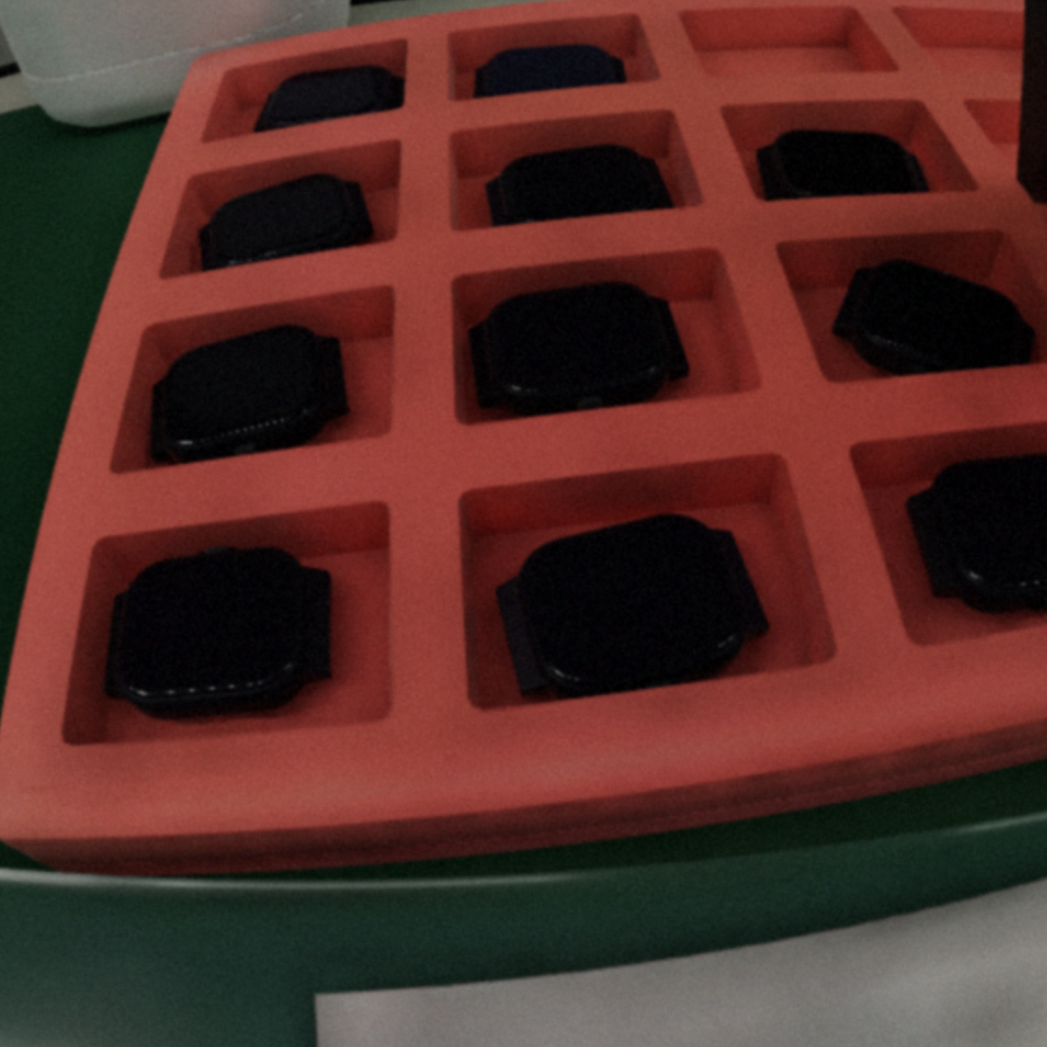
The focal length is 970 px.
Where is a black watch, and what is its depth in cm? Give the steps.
Position in the image: (619, 584)
Endpoints: (506, 639), (750, 581)
Size in pixels = √((750 − 506)² + (639 − 581)²) = 251 px
Real size ≈ 6.1 cm
Distance from the camera = focal length × real size ÷ size in pixels = 970 × 6.1 ÷ 251 = 23.6 cm
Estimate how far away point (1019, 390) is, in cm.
24.9
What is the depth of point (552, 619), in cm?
22.6
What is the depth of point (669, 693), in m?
0.21
